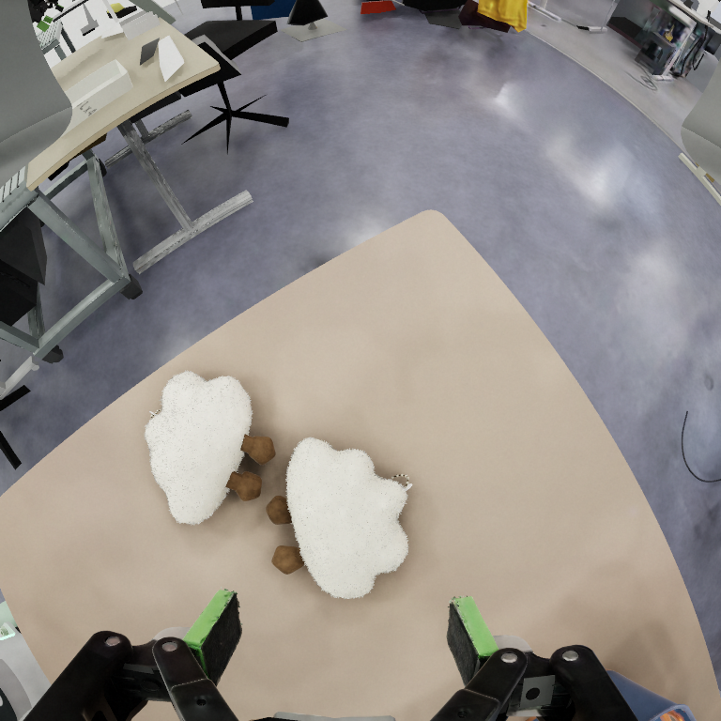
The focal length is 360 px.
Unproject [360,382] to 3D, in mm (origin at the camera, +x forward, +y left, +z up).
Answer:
(256, 0, -16)

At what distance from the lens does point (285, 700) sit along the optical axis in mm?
186

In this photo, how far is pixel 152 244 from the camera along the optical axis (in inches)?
52.90

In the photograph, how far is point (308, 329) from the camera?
0.267 metres

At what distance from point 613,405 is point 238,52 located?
77.71 inches

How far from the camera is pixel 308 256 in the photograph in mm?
1295

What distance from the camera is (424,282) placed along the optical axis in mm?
277

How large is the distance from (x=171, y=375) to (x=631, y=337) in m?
1.552

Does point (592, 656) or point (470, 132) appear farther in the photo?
point (470, 132)

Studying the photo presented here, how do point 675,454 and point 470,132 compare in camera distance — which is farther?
point 470,132

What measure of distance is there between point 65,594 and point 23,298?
1.203 metres

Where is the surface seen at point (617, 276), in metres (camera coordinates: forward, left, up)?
(1.263, -1.100, 0.360)

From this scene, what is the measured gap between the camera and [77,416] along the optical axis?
1.138m

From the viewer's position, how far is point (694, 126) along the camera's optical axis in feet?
0.026

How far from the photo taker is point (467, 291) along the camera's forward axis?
27.5cm

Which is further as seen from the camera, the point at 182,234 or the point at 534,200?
the point at 534,200

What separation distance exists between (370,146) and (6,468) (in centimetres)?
228.4
